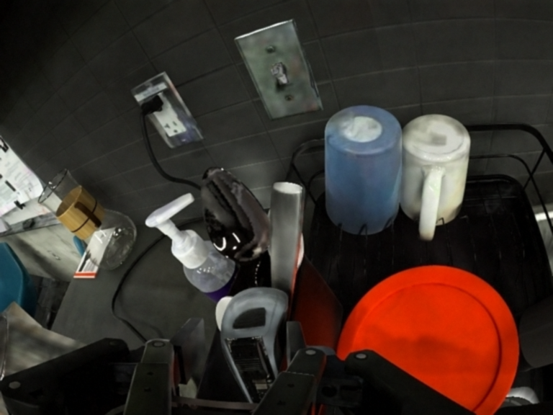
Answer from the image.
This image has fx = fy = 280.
distance camera to the blue beaker at (371, 149) - 0.214 m
the black dish rack at (543, 143) camera depth - 0.198 m
distant one of the surface at (39, 42), the glass coffee maker at (81, 217) - the glass coffee maker at (81, 217)
the surface at (3, 148) camera range - 0.632 m
